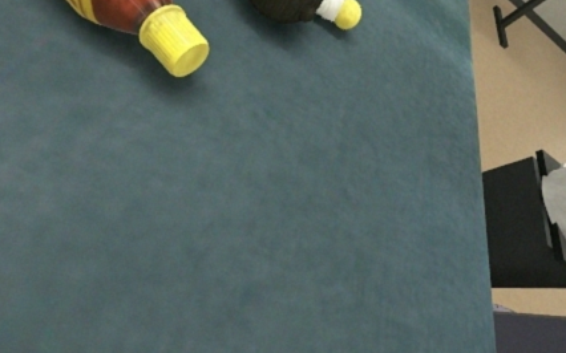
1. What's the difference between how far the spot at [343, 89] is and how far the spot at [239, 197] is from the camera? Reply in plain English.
The spot at [343, 89] is farther by 8.6 cm.
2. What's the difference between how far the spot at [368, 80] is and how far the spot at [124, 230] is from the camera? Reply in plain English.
The spot at [368, 80] is farther by 14.8 cm.
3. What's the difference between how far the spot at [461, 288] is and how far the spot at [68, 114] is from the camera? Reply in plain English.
The spot at [461, 288] is farther by 10.4 cm.
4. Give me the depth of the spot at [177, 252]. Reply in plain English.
It's roughly 16.2 cm from the lens.
